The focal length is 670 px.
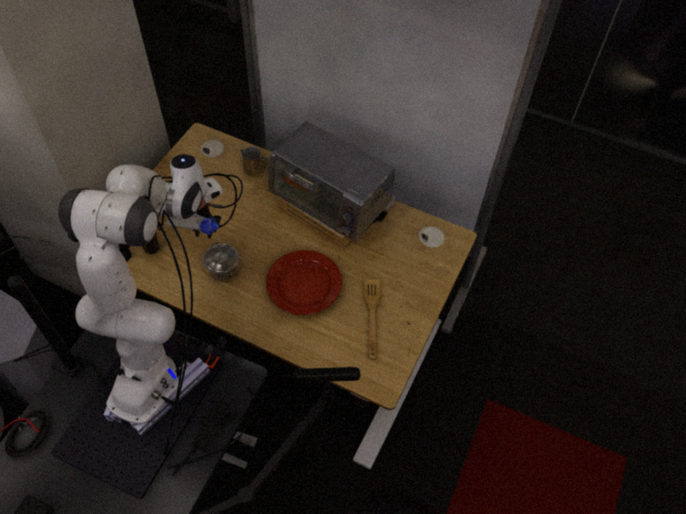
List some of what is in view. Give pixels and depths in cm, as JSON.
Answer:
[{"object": "wooden slotted spatula", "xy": [371, 304], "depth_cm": 223.9}, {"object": "grey toaster oven", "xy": [311, 165], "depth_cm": 226.7}, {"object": "metal pitcher", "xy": [250, 168], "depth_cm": 252.3}, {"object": "red plate", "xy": [290, 278], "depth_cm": 229.8}]

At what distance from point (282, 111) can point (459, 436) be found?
1.504 meters

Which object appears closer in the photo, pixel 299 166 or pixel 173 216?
pixel 173 216

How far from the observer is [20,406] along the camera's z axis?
108.35 inches

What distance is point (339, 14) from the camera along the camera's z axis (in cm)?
224.6

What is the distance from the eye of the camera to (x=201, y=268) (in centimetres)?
232.2

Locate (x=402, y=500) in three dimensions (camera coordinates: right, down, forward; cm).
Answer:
(22.7, 93.6, 257.8)

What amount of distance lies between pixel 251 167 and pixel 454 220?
850mm

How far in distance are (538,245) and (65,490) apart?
7.698 feet

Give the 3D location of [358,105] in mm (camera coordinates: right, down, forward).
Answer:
(56, -567, 2516)

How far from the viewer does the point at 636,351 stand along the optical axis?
2972 millimetres

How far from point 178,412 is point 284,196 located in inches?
33.23

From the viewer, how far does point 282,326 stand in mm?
2200

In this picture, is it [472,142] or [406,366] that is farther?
[472,142]

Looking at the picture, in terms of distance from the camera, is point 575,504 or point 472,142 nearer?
point 472,142

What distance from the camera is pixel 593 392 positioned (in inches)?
112.34

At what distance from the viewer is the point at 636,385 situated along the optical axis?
287.7 centimetres

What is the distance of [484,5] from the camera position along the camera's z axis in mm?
1982
